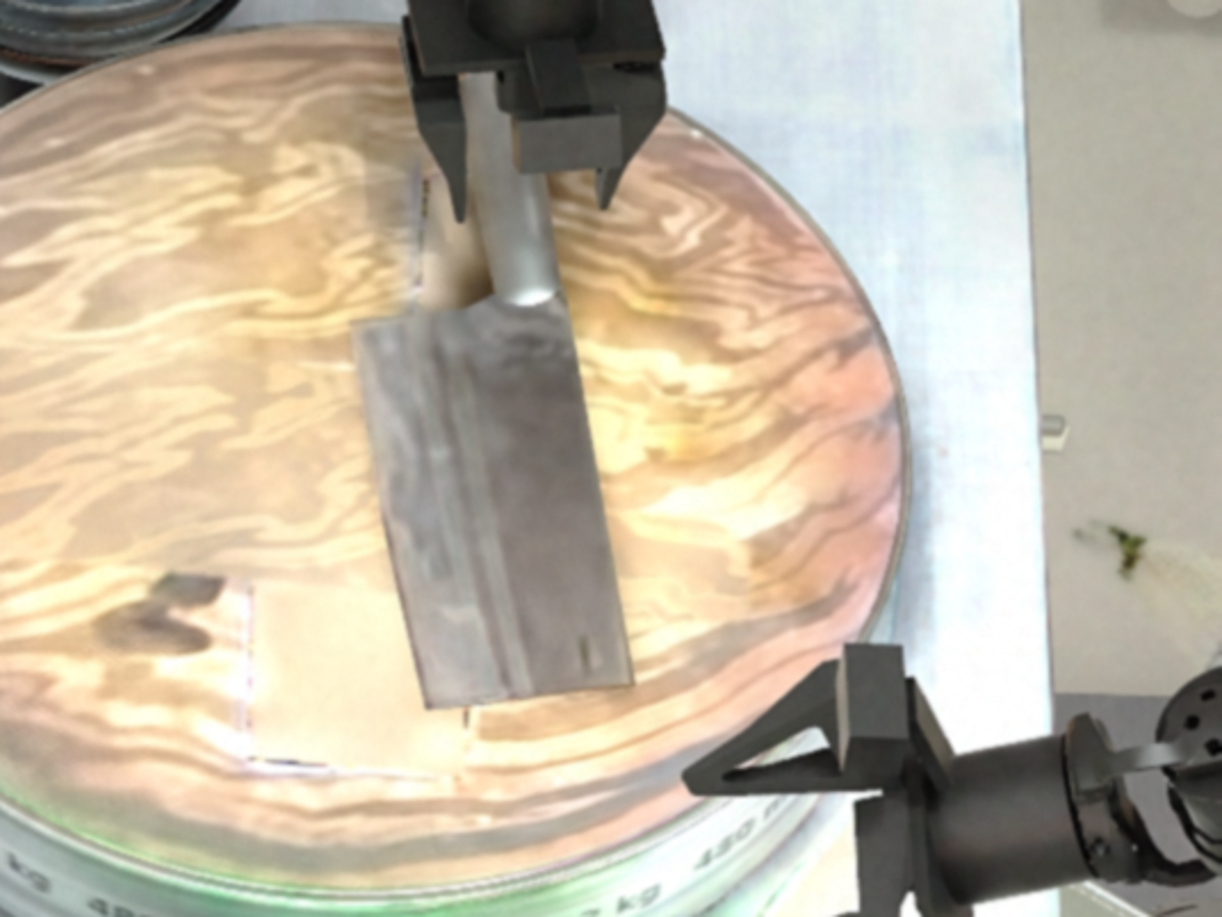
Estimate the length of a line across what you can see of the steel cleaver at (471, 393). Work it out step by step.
Actual size ≈ 9.5 cm
Edges: (362, 413), (581, 374)
Apparent size = √((581 − 362)² + (413 − 374)²) = 222 px
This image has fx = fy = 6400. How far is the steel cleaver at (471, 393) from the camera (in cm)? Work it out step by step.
Depth = focal length × actual size / apparent size = 6400 × 9.5 / 222 = 273.9 cm
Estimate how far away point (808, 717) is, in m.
2.45
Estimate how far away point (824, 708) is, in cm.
244.6
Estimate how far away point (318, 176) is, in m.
2.81
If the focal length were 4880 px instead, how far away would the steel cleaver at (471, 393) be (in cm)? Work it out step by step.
Depth = focal length × actual size / apparent size = 4880 × 9.5 / 222 = 208.8 cm
